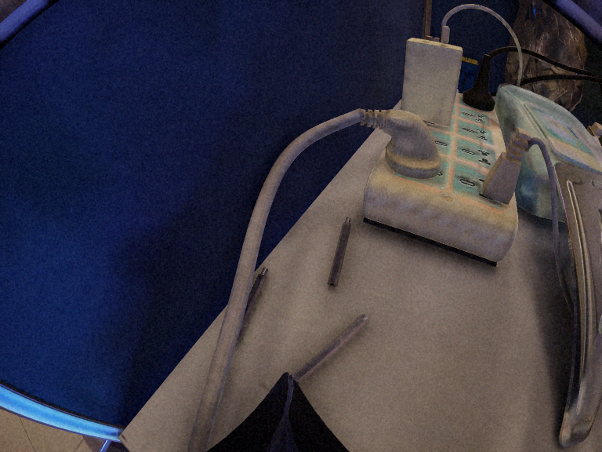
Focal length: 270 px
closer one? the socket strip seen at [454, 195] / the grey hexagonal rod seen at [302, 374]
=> The grey hexagonal rod
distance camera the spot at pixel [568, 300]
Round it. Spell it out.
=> Ten centimetres
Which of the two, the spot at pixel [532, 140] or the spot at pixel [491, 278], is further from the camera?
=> The spot at pixel [491, 278]
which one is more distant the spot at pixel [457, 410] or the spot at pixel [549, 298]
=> The spot at pixel [549, 298]
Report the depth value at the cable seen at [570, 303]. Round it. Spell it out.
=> Ten centimetres
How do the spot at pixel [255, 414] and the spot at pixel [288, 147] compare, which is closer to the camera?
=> The spot at pixel [255, 414]
